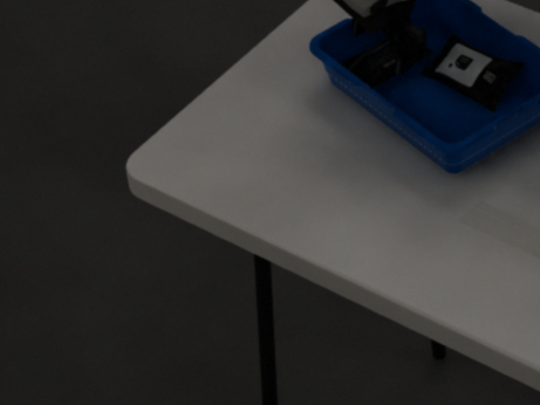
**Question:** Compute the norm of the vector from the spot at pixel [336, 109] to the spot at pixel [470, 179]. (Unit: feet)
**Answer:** 0.8

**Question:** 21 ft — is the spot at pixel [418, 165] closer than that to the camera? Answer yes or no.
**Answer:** Yes

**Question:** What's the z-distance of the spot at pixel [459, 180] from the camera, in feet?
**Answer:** 9.5

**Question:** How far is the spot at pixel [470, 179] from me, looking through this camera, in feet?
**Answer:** 9.5

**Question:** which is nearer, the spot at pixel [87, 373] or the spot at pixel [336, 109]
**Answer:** spot at pixel [336, 109]

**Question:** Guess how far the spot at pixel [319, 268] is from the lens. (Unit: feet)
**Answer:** 9.2

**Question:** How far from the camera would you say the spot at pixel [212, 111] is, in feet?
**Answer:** 10.0

